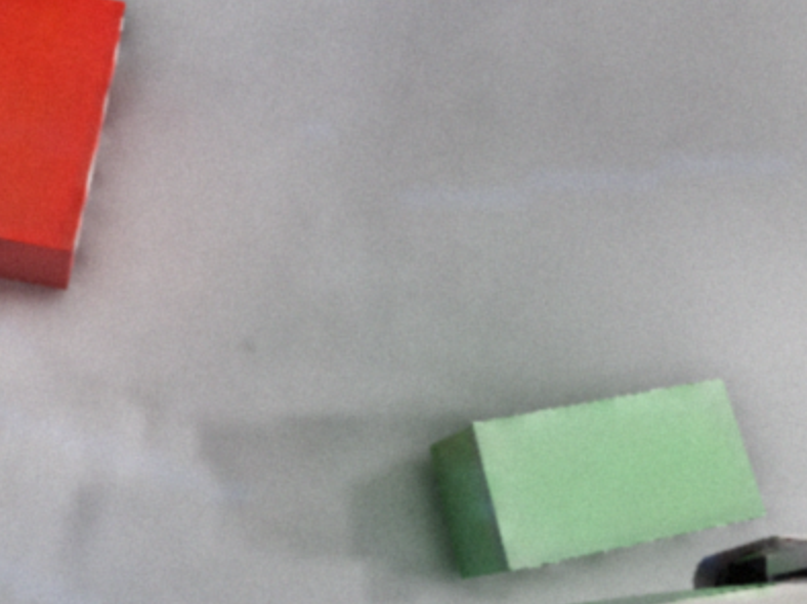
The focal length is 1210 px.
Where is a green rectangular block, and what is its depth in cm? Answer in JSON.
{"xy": [613, 449], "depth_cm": 25.0}
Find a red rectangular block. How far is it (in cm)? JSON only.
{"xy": [35, 146], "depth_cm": 25.1}
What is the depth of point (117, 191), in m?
0.282
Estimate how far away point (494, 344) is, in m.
0.285
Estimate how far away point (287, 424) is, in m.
0.269
